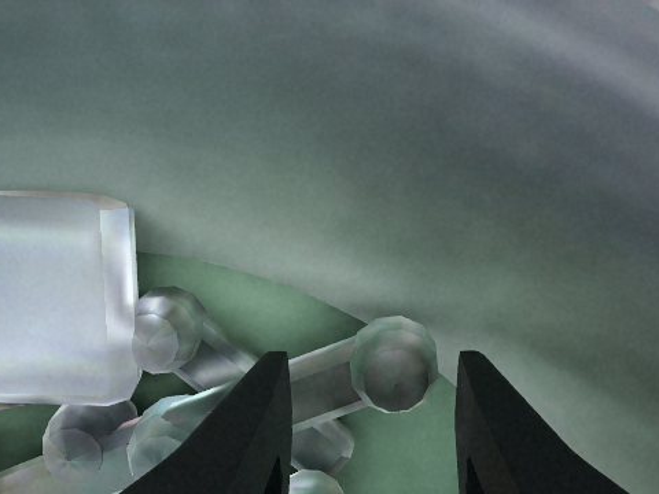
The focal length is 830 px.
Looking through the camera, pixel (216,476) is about 8 cm away.
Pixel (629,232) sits 8 cm from the camera.
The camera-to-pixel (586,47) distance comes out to 7 cm.
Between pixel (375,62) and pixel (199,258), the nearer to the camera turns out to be pixel (375,62).
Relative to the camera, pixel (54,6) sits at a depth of 8 cm.
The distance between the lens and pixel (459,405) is 11 cm.
